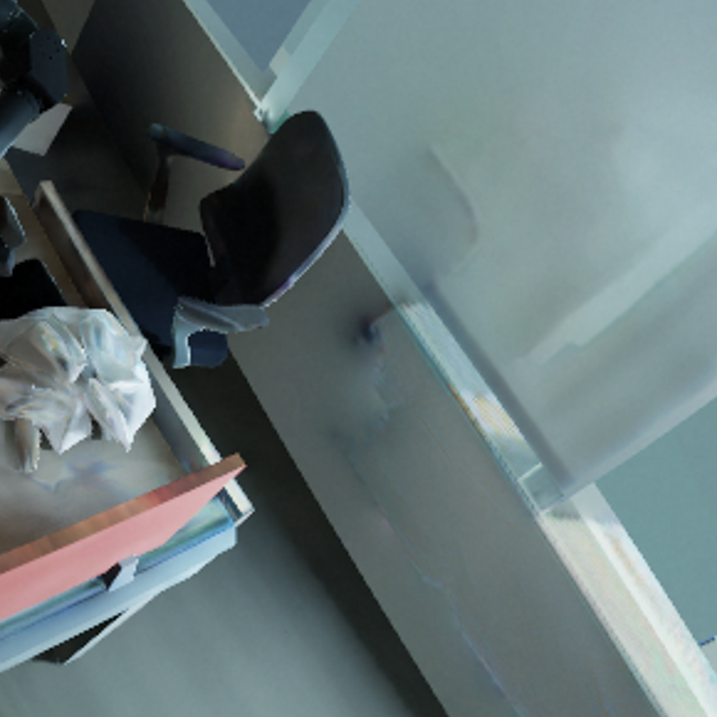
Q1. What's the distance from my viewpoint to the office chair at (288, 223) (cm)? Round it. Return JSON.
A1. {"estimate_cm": 186}

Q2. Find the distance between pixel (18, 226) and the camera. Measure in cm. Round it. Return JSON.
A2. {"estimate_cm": 152}

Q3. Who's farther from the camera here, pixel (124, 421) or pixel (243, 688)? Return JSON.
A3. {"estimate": "pixel (243, 688)"}

